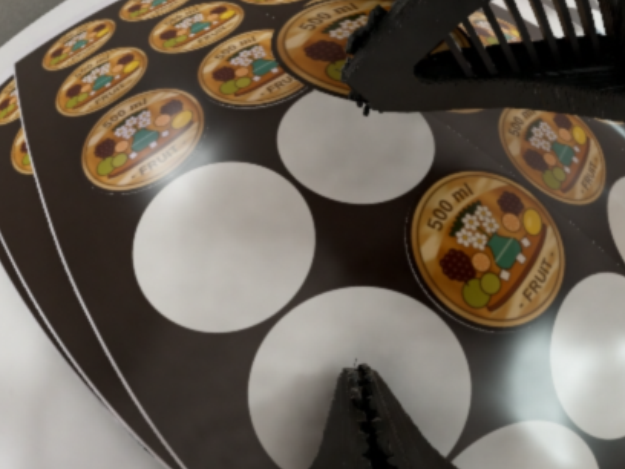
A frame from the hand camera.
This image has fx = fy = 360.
The in-plane displacement between the gripper axis and the sticker at x=153, y=124 amounts to 8cm to the left and 5cm up.
Depth-wise, along the approach, the sticker at x=153, y=124 lies in front of the fingers by 8cm.
With respect to the gripper tips, the lateral displacement of the black sticker sheets at x=19, y=223 is 14cm to the left.
